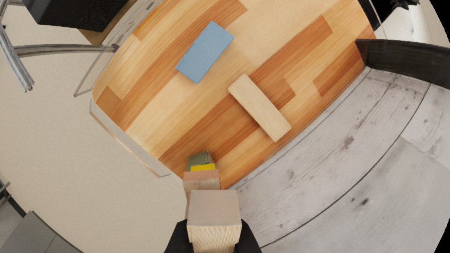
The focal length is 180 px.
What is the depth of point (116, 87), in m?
0.201
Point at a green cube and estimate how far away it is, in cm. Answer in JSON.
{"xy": [192, 160], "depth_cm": 22.4}
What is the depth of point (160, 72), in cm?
19.6
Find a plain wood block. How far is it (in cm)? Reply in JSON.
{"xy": [244, 95], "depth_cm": 20.0}
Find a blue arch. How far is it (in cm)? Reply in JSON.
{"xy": [200, 53], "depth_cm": 16.1}
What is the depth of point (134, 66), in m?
0.192
